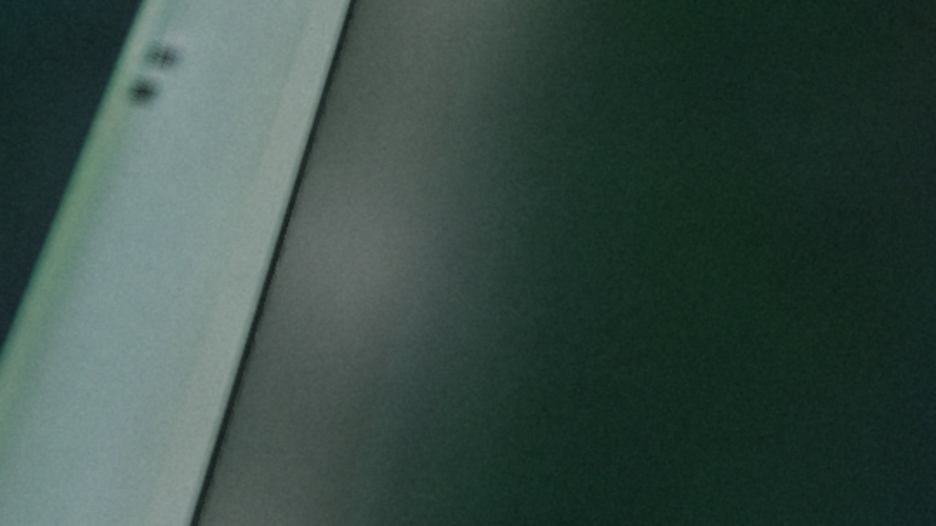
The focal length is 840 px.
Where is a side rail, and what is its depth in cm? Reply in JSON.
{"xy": [59, 474], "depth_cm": 14.7}
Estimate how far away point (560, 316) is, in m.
0.160
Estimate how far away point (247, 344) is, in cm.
15.6
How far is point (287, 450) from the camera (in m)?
0.152
